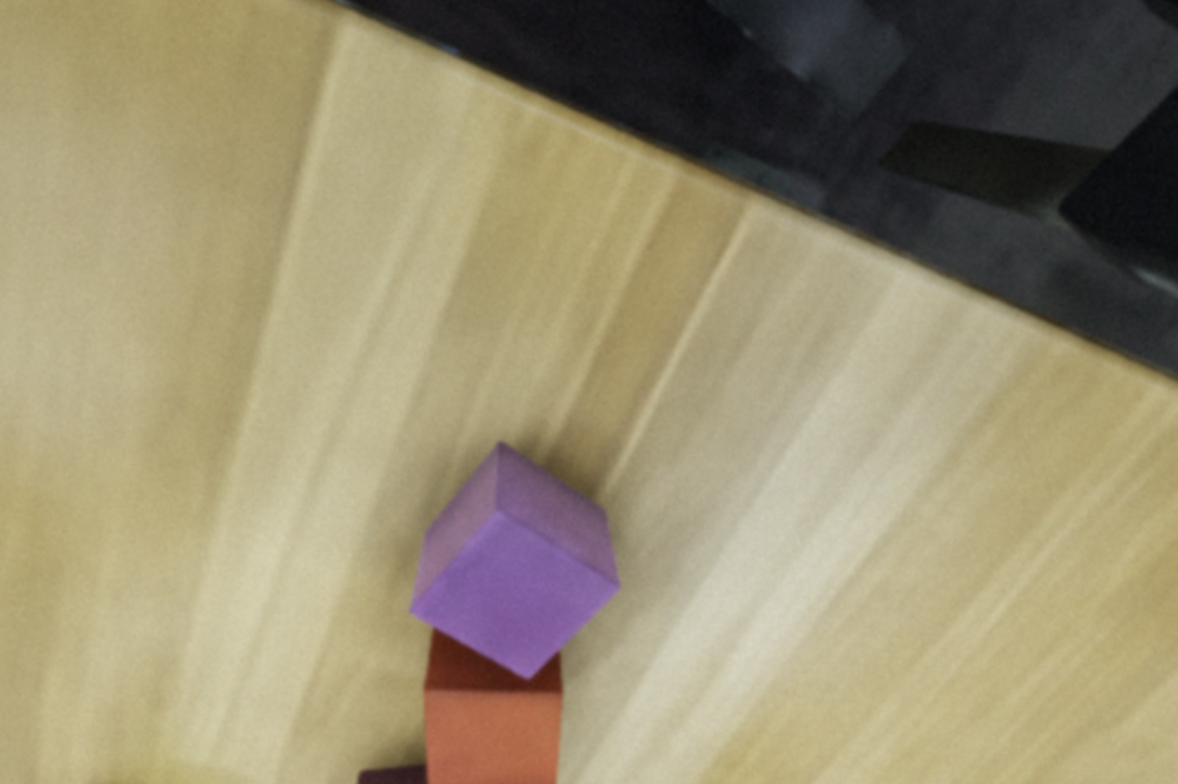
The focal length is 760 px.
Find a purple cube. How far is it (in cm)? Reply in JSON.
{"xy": [510, 580], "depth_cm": 12.3}
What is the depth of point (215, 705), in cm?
17.1
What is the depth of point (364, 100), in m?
0.11
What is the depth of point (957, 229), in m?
0.83
